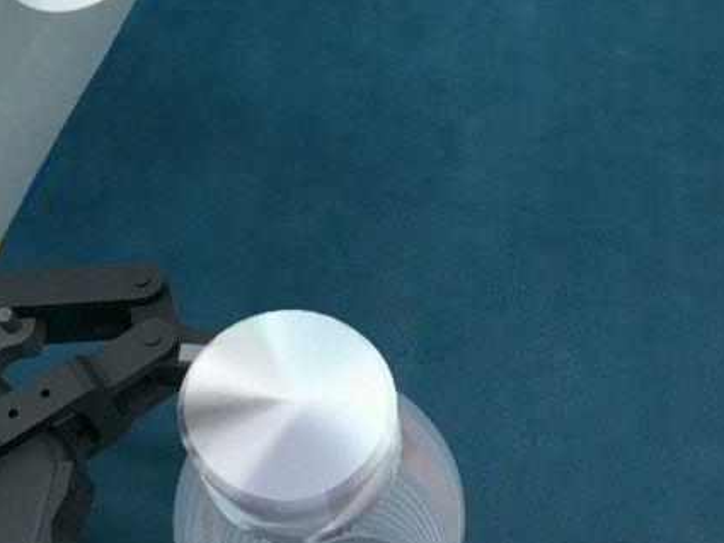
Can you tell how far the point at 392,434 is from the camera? approximately 125 mm
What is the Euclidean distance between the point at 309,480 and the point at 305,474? approximately 1 mm
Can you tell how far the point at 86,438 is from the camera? approximately 238 mm
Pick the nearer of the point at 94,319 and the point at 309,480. the point at 309,480
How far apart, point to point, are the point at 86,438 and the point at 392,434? approximately 142 mm
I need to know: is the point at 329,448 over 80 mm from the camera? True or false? true
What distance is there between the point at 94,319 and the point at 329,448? approximately 150 mm
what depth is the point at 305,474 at approximately 119 mm
